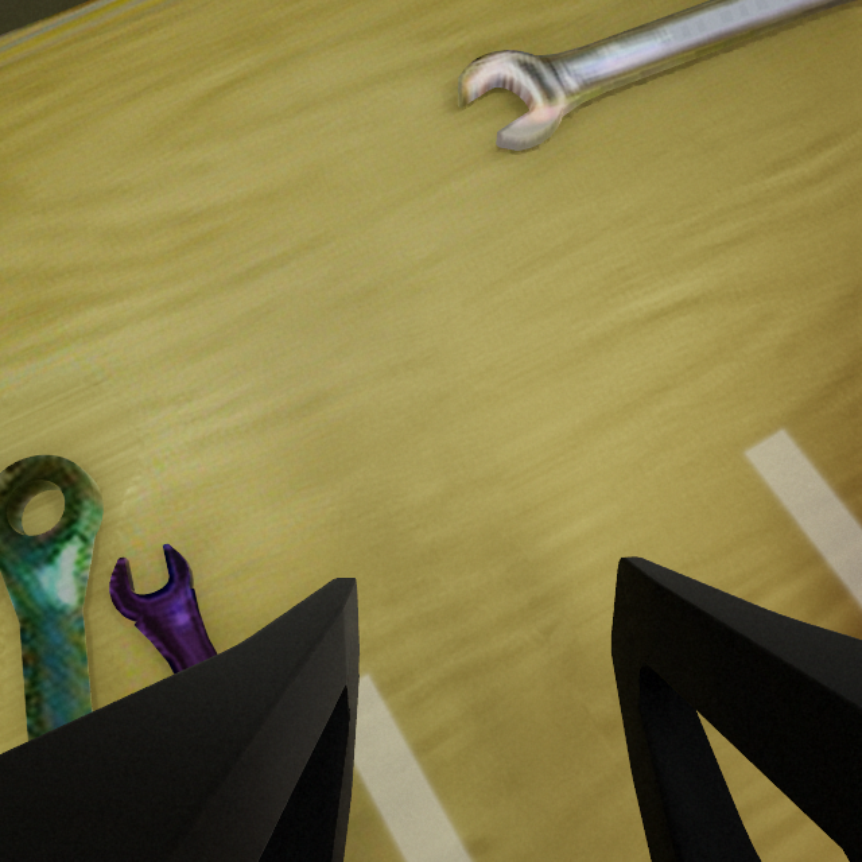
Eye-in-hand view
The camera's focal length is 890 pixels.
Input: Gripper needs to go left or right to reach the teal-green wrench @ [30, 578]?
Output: Left for the teal-green wrench @ [30, 578].
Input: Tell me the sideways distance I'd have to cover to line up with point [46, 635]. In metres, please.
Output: Roughly 0.088 m left.
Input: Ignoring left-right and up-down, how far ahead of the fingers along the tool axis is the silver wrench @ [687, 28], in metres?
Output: About 0.172 m, forward only.
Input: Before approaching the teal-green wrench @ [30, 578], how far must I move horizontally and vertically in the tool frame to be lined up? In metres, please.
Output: The gripper should go 0.093 m left and 0.036 m down.
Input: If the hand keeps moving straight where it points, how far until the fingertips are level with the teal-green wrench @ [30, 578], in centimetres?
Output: 6.6 cm or so.
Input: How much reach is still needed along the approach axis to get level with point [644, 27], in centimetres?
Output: Around 17.3 cm to go.
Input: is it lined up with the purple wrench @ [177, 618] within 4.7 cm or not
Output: no
